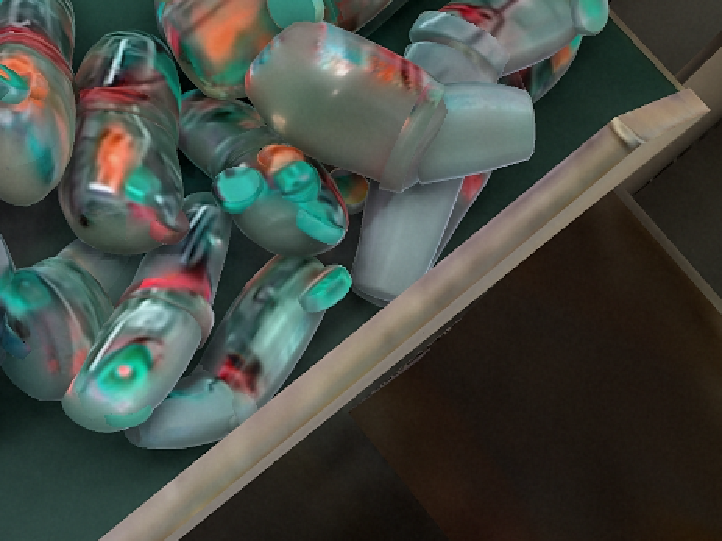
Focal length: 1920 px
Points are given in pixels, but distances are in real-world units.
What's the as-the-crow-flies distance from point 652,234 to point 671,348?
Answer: 92 millimetres
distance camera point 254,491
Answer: 1638 millimetres
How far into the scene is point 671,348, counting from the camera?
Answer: 1185 millimetres
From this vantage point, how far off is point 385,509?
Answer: 1662 millimetres
